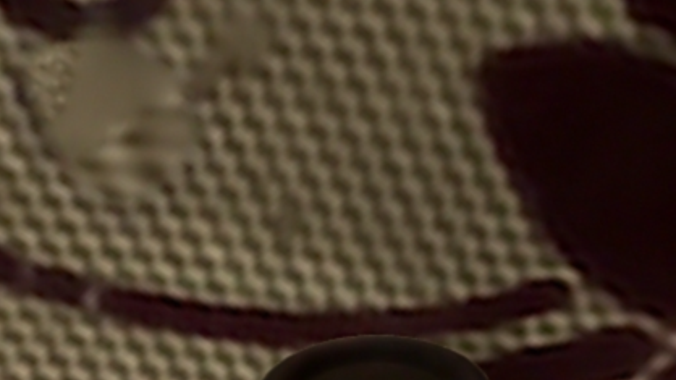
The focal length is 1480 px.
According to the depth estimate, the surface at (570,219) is 152 mm from the camera.
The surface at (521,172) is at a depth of 150 mm.
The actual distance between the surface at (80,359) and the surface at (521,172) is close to 52 mm.
